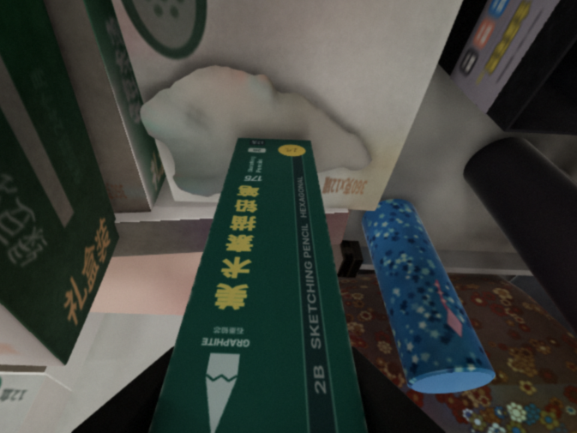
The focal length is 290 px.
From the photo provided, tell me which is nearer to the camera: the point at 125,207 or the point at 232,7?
the point at 232,7

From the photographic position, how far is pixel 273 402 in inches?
2.71

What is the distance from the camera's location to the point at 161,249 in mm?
303

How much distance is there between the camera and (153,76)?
19.0cm

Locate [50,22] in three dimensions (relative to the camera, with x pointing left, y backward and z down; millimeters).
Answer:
(137, -163, -111)

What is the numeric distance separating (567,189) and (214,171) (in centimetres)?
27.3

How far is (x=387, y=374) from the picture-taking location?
0.981 ft

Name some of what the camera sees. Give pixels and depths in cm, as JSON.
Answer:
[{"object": "dark cylindrical tumbler", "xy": [567, 231], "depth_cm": 22.2}, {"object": "green pencil box", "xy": [250, 331], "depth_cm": 8.3}, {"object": "blue speckled cylinder", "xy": [405, 267], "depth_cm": 28.3}]

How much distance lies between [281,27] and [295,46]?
0.044 ft

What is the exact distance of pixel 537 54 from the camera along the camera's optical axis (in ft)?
0.509

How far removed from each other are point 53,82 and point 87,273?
0.443 feet

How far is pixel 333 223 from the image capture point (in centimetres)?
29.5

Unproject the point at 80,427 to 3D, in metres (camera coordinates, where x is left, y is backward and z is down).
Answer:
(0.043, -0.057, 0.043)

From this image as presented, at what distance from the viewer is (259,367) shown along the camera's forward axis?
0.247 feet

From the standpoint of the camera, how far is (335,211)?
0.934ft

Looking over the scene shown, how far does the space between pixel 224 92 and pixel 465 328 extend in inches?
10.00

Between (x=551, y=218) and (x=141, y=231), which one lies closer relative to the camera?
(x=551, y=218)

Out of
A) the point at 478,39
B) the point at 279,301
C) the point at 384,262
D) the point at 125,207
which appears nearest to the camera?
the point at 279,301
